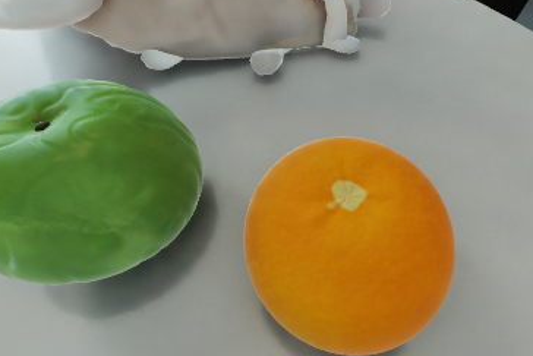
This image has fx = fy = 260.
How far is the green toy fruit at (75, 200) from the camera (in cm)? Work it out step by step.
Real size ≈ 6.8 cm
Edge pixels: (38, 86), (101, 278)
Size in pixels = √((101 − 38)² + (278 − 86)²) = 202 px
Distance = focal length × real size ÷ size in pixels = 260 × 6.8 ÷ 202 = 8.8 cm
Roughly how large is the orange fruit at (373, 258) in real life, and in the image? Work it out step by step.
Real size ≈ 6.2 cm
Edge pixels: (251, 197), (446, 294)
Size in pixels = √((446 − 251)² + (294 − 197)²) = 218 px
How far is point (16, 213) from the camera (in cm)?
7.0
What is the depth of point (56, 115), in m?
0.085
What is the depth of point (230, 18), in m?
0.191
